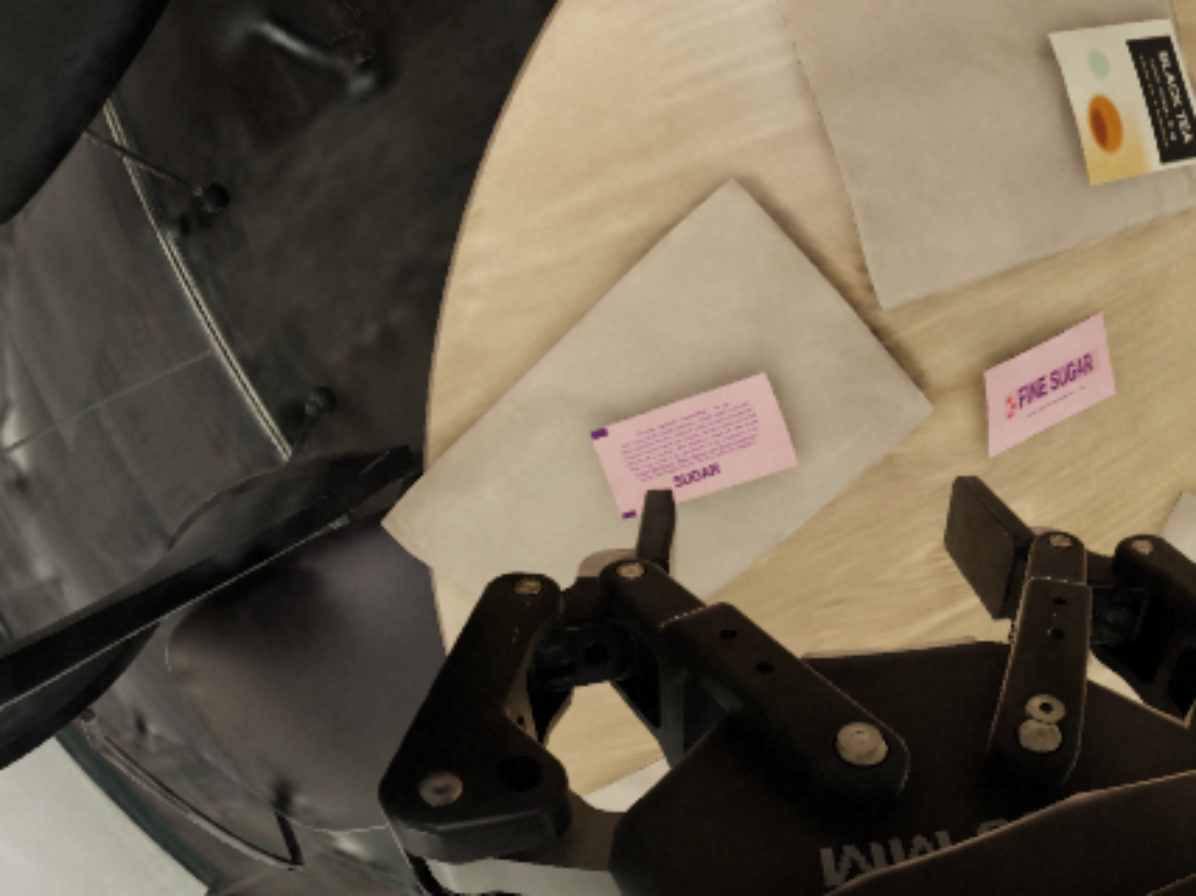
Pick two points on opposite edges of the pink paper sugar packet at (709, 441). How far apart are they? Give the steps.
Real size ≈ 6.1 cm
Edges: (608, 475), (783, 417)
Apparent size = sqrt((783 - 608)^2 + (475 - 417)^2) = 184 px
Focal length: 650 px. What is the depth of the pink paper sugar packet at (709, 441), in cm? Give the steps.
Depth = focal length * real size / apparent size = 650 * 6.1 / 184 = 21.5 cm
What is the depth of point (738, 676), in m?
0.078
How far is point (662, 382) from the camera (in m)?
0.209
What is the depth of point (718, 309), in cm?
20.1
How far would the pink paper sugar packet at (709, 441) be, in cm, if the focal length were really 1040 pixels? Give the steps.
Depth = focal length * real size / apparent size = 1040 * 6.1 / 184 = 34.5 cm
